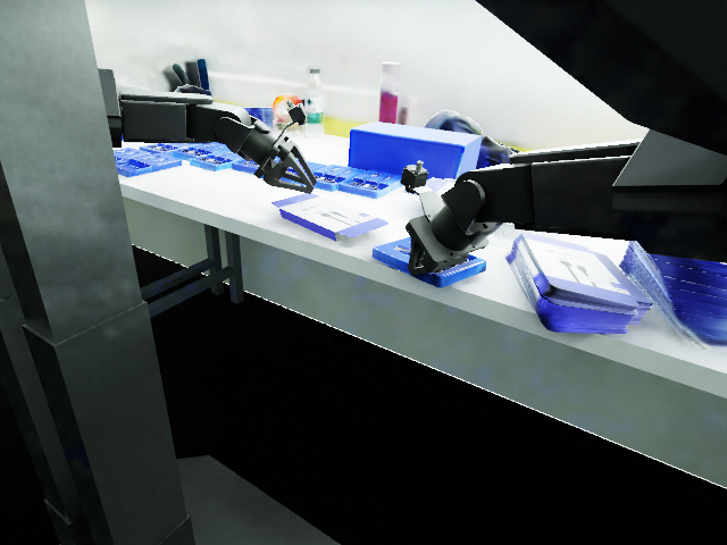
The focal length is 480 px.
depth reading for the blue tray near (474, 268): 699 mm
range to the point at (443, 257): 596 mm
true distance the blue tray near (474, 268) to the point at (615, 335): 193 mm
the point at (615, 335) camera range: 602 mm
